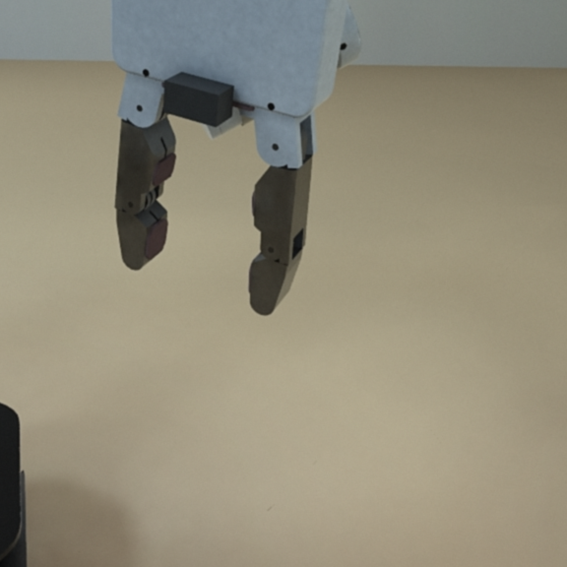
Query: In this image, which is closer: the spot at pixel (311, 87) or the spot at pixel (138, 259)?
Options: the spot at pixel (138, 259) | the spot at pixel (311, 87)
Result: the spot at pixel (311, 87)
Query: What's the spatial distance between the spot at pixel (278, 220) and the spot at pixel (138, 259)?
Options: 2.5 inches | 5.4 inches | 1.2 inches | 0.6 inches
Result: 5.4 inches
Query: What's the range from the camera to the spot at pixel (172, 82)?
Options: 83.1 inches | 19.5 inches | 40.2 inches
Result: 19.5 inches
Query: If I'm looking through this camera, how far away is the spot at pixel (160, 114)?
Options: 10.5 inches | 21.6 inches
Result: 21.6 inches
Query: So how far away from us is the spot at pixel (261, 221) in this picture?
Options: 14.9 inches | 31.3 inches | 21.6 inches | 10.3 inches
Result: 21.6 inches
